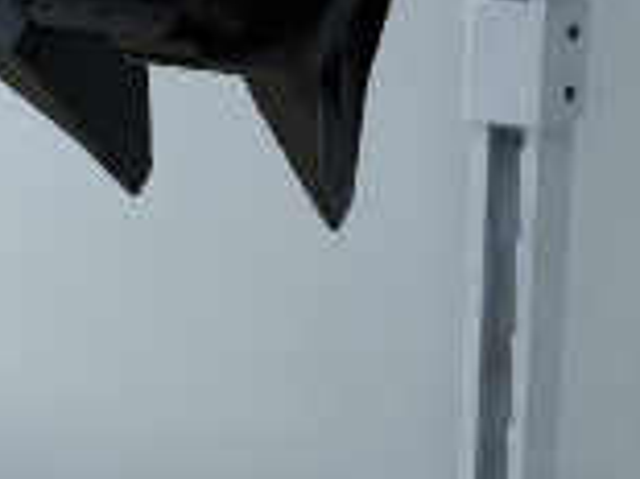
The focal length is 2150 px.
How far is the spot at 456,311 from me, looking through this camera? 91.3 cm
Is the spot at 604,72 further away from the camera than the spot at 146,324? no
The spot at 262,270 is how far from the camera? 96.5 cm
